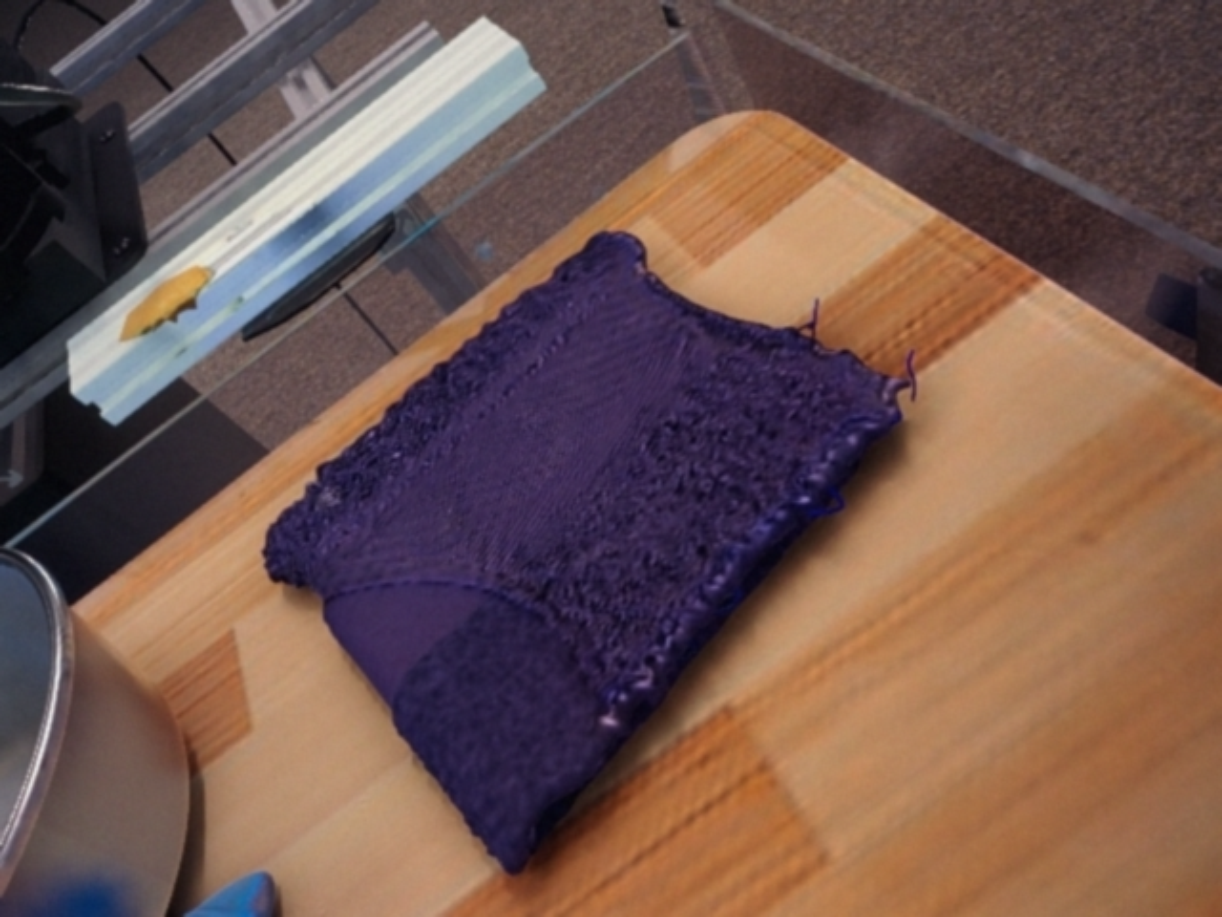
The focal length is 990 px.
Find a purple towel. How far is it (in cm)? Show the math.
Position in the image: (518, 566)
Opposite edges: (387, 705), (732, 317)
Size in pixels = sqrt((732 - 387)^2 + (705 - 317)^2) = 519 px
Actual size ≈ 9.6 cm
Depth = focal length * actual size / size in pixels = 990 * 9.6 / 519 = 18.3 cm
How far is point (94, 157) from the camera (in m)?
0.473
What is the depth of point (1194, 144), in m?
0.847
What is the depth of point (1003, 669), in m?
0.139
